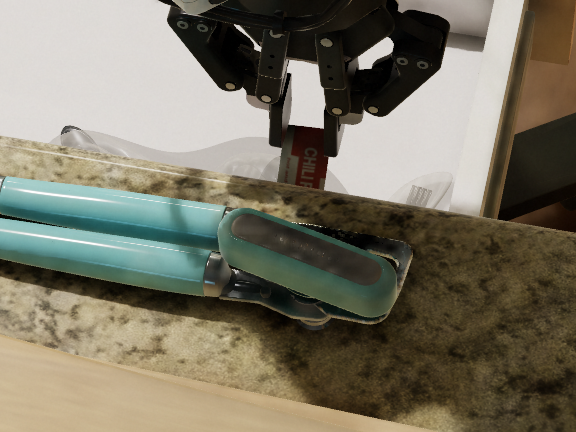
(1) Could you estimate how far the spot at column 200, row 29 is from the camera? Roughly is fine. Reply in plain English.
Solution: 4 ft, roughly.
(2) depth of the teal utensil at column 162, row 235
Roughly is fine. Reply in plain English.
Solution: The teal utensil at column 162, row 235 sits about 4 ft away.
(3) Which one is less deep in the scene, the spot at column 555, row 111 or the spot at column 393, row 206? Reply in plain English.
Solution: The spot at column 393, row 206 is closest.
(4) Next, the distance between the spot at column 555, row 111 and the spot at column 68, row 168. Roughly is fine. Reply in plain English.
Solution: 4 ft or so.
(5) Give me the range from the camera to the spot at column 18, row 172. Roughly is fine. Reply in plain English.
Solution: 5 ft from the camera.
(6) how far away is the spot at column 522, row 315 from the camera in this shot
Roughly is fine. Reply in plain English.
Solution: The camera is 4 ft from the spot at column 522, row 315.
